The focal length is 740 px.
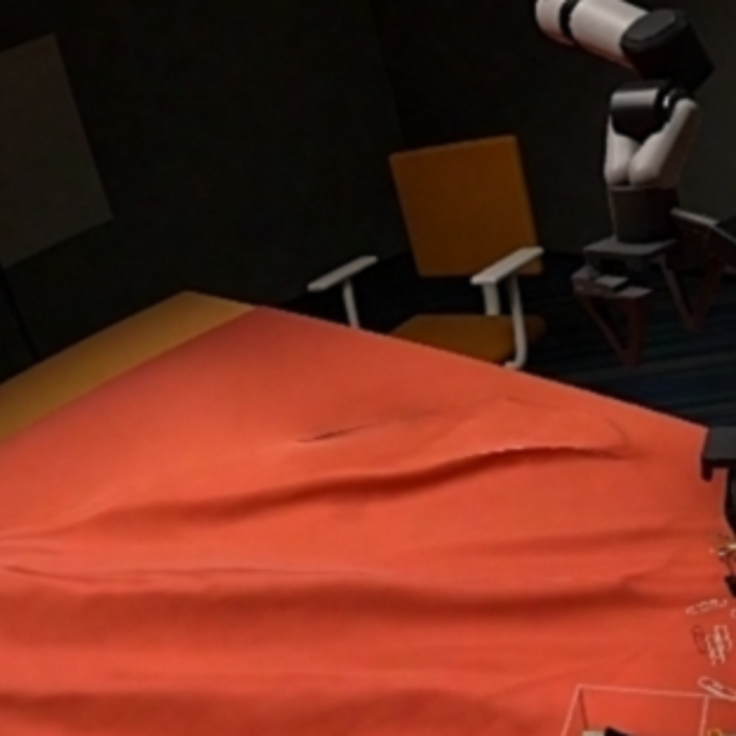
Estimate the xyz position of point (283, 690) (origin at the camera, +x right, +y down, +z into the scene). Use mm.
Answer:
(-67, 232, 503)

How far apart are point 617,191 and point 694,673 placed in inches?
14.41

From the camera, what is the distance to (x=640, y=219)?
544mm

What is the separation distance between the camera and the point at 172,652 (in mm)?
581

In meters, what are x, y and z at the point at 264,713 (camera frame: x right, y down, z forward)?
(-0.081, 0.248, 0.495)

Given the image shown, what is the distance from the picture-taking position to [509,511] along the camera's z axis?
0.672m

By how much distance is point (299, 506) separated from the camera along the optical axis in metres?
0.766

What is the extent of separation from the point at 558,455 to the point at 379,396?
36.0cm

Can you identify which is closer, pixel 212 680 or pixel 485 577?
pixel 212 680

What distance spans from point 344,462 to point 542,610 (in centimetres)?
31.8

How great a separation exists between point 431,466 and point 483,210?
140.6 cm

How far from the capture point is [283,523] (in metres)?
0.760

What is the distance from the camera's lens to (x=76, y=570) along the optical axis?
0.733m

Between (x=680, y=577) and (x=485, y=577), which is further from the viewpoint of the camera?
(x=485, y=577)

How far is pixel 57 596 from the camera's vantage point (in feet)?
2.209

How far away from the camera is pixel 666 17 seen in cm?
52.3
